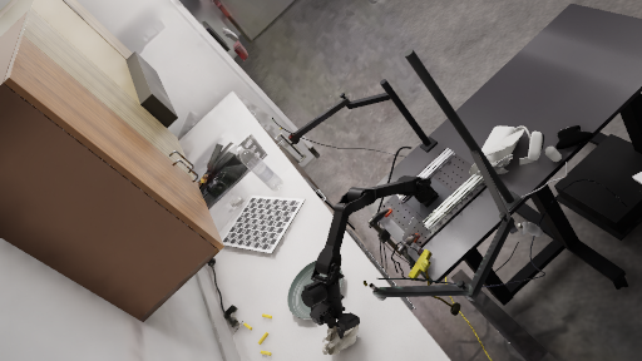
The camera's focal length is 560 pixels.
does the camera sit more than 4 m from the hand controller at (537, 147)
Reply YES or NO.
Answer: NO
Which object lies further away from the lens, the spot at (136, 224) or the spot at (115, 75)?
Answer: the spot at (115, 75)
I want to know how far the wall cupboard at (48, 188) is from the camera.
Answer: 1.45 m
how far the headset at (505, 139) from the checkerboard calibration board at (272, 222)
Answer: 1.09 m
